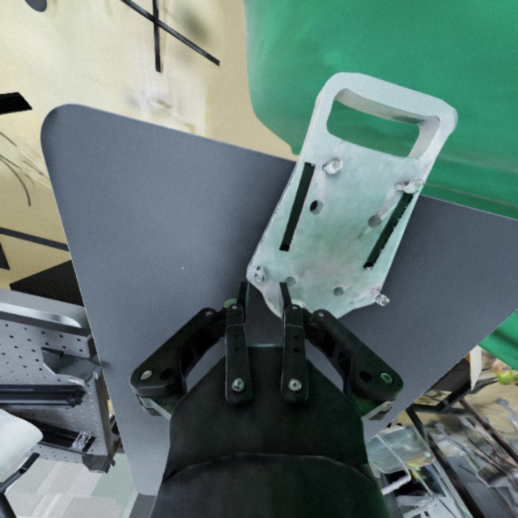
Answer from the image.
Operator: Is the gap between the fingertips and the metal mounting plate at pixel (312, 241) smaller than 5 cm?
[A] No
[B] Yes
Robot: [A]
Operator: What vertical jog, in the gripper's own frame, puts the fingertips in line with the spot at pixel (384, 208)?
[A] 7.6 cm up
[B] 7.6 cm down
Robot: [A]
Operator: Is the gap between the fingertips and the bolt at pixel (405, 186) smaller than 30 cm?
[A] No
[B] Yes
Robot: [B]
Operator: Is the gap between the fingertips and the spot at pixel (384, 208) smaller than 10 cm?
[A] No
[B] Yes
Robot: [A]
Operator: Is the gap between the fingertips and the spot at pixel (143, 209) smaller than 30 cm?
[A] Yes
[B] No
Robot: [A]
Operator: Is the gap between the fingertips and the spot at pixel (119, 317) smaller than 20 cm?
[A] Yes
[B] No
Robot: [B]
